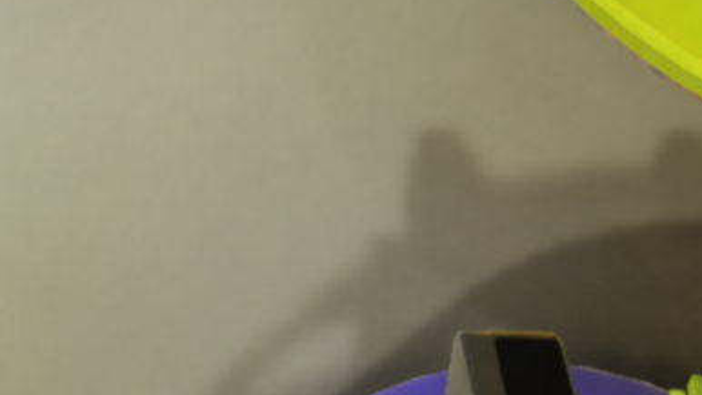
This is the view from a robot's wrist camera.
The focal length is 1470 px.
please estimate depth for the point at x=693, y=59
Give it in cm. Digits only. 19.2
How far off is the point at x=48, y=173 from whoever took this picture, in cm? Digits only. 29.2
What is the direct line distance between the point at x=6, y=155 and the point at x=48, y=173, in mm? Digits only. 9
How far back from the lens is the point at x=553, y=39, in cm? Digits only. 27.8
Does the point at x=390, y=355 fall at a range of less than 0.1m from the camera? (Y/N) N.
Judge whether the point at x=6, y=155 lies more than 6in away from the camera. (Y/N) Y.
